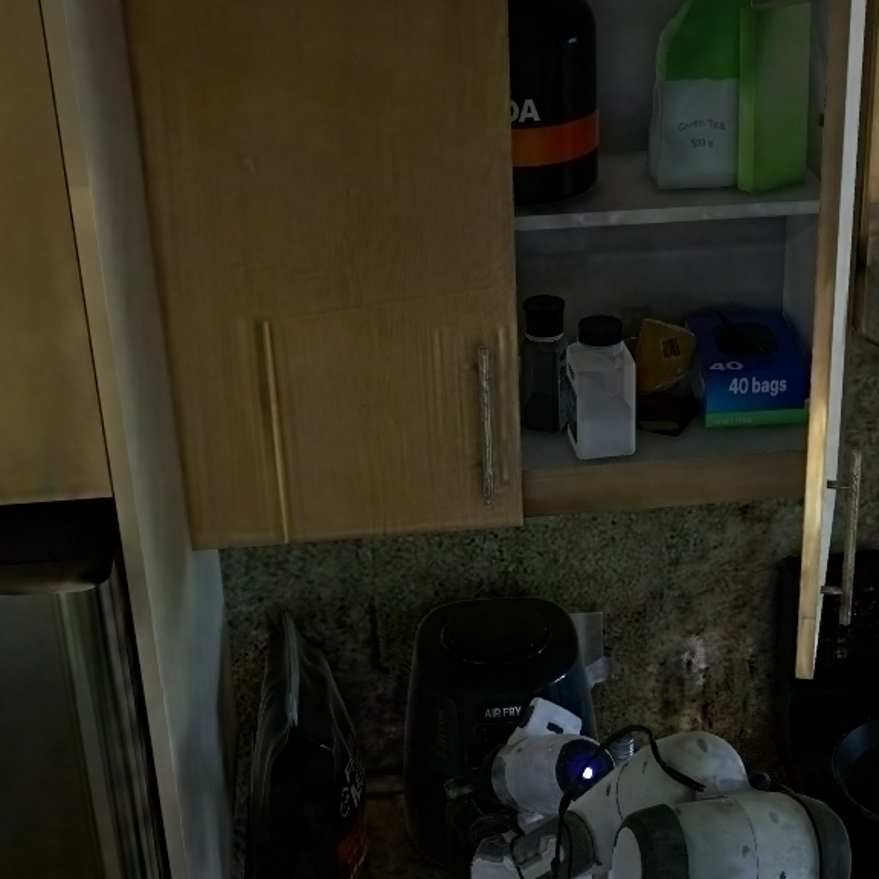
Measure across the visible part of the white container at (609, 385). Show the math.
Physical span ≈ 8.9 cm
Opposite edges: (567, 398), (636, 398)
Apparent span = 636 - 567 = 69 px
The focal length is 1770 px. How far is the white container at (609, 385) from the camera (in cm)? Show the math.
Depth = focal length × physical span / apparent span = 1770 × 8.9 / 69 = 228.3 cm
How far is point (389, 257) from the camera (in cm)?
201.6
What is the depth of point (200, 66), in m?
1.89
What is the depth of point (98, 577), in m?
1.65
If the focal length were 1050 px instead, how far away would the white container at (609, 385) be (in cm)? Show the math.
Depth = focal length × physical span / apparent span = 1050 × 8.9 / 69 = 135.4 cm
